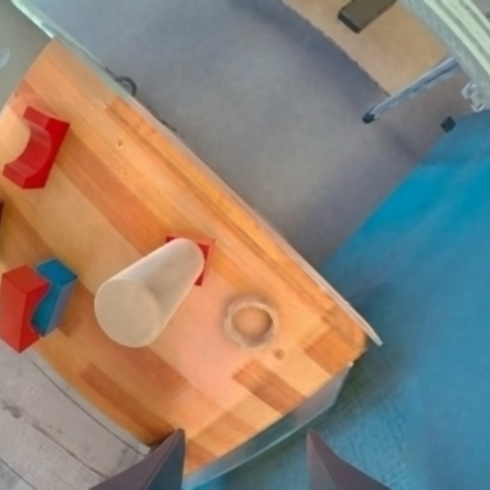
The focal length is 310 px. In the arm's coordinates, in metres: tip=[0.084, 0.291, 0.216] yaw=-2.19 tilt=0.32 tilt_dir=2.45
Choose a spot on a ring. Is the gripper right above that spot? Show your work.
Ring: pixel (232, 309)
Where the gripper would land: (252, 332)
Offset right in the image ≈ -0.014 m
Offset up in the image ≈ 0.026 m
Image right, in the arm's axes = (cos(yaw), sin(yaw)) = (cos(-2.19), sin(-2.19)) = (-0.580, -0.814)
Image up, in the arm's axes = (-sin(yaw), cos(yaw)) = (0.814, -0.580)
Move = offset right * image right + offset up * image up = -0.014 * (-0.580, -0.814) + 0.026 * (0.814, -0.580) = (0.029, -0.004) m
Goal = tip + move = (0.084, 0.291) + (0.029, -0.004) = (0.113, 0.287) m
Length of the move = sqrt(0.029^2 + (-0.004)^2) = 0.029 m
Lined up (within 0.02 m)? 0.029 >= 0.02, so no
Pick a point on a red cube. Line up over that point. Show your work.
Red cube: pixel (207, 249)
Where the gripper would land: (252, 332)
Offset right in the image ≈ -0.028 m
Offset up in the image ≈ 0.072 m
Image right, in the arm's axes = (cos(yaw), sin(yaw)) = (cos(-2.19), sin(-2.19)) = (-0.580, -0.814)
Image up, in the arm's axes = (-sin(yaw), cos(yaw)) = (0.814, -0.580)
Move = offset right * image right + offset up * image up = -0.028 * (-0.580, -0.814) + 0.072 * (0.814, -0.580) = (0.075, -0.019) m
Goal = tip + move = (0.084, 0.291) + (0.075, -0.019) = (0.159, 0.272) m
Length of the move = sqrt(0.075^2 + (-0.019)^2) = 0.077 m
Lined up to begin with (within 0.02 m)? 0.077 >= 0.02, so no
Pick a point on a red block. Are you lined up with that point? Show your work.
Red block: pixel (15, 332)
Where the gripper would land: (252, 332)
Offset right in the image ≈ -0.179 m
Offset up in the image ≈ 0.011 m
Image right, in the arm's axes = (cos(yaw), sin(yaw)) = (cos(-2.19), sin(-2.19)) = (-0.580, -0.814)
Image up, in the arm's axes = (-sin(yaw), cos(yaw)) = (0.814, -0.580)
Move = offset right * image right + offset up * image up = -0.179 * (-0.580, -0.814) + 0.011 * (0.814, -0.580) = (0.113, 0.139) m
Goal = tip + move = (0.084, 0.291) + (0.113, 0.139) = (0.197, 0.430) m
Length of the move = sqrt(0.113^2 + 0.139^2) = 0.179 m
Lined up (within 0.02 m)? 0.179 >= 0.02, so no
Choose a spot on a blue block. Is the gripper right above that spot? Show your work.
Blue block: pixel (55, 305)
Where the gripper would land: (252, 332)
Offset right in the image ≈ -0.158 m
Offset up in the image ≈ 0.024 m
Image right, in the arm's axes = (cos(yaw), sin(yaw)) = (cos(-2.19), sin(-2.19)) = (-0.580, -0.814)
Image up, in the arm's axes = (-sin(yaw), cos(yaw)) = (0.814, -0.580)
Move = offset right * image right + offset up * image up = -0.158 * (-0.580, -0.814) + 0.024 * (0.814, -0.580) = (0.111, 0.115) m
Goal = tip + move = (0.084, 0.291) + (0.111, 0.115) = (0.195, 0.406) m
Length of the move = sqrt(0.111^2 + 0.115^2) = 0.160 m
Lined up (within 0.02 m)? 0.160 >= 0.02, so no
